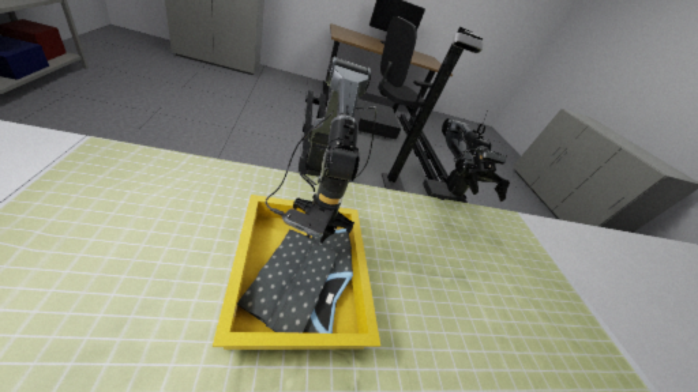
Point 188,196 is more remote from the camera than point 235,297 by 22cm.
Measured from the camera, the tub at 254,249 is 66cm away.
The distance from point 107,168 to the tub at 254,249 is 48cm.
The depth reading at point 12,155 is 67cm.
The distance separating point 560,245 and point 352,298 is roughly 96cm.
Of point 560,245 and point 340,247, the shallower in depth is point 340,247.
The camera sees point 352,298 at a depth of 64cm.
